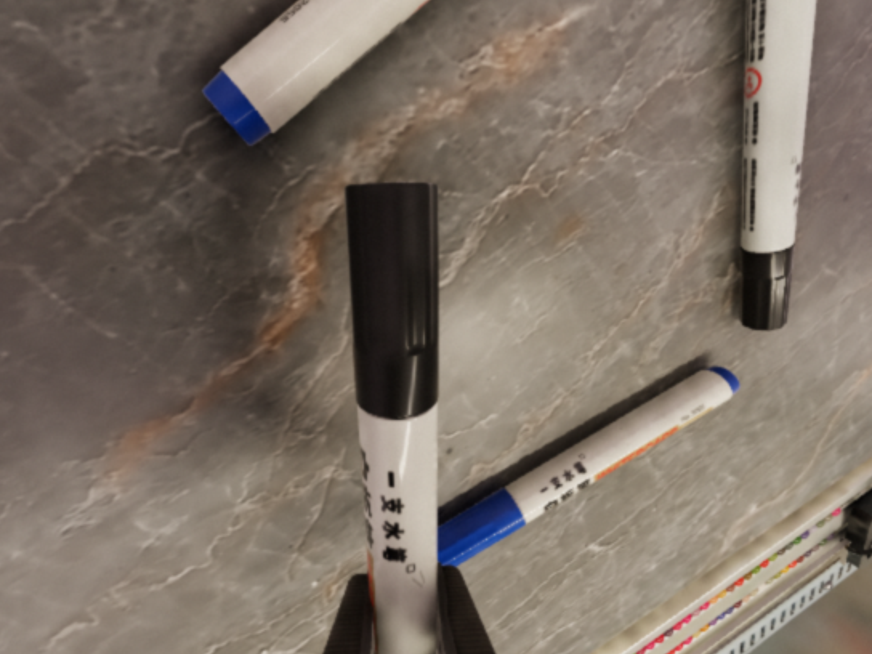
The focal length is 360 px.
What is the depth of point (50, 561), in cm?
9.8
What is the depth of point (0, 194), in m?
0.072
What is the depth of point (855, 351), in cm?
19.1
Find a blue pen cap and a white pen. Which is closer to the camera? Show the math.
Blue pen cap: pixel (465, 539), depth: about 12.7 cm
White pen: pixel (390, 457), depth: about 5.7 cm
Comparison: 5.7 < 12.7
Closer to the camera: white pen
